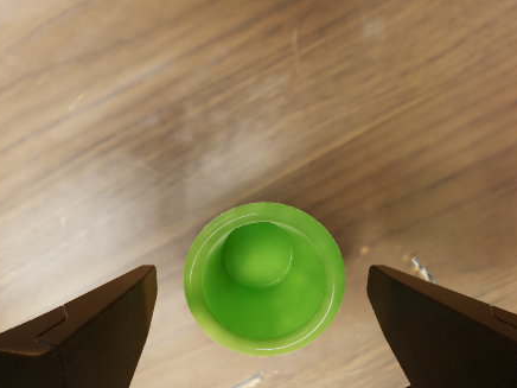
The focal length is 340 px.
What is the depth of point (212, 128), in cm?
12.9
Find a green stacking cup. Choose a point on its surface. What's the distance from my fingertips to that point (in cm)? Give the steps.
Where the fingertips would meet: pixel (262, 281), depth ≈ 10.8 cm
Green stacking cup: pixel (263, 285), depth ≈ 13.6 cm
Ahead = object depth − fingertip depth = 13.6 − 10.8 = 2.8 cm
Right of the fingertips ≈ 0.3 cm
Down from the fingertips ≈ 0.9 cm
Distance = √(ahead² + right² + down²) = √(2.8² + 0.3² + 0.9²) = 3.0 cm
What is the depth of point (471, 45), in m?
0.123
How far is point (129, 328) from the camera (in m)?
0.084
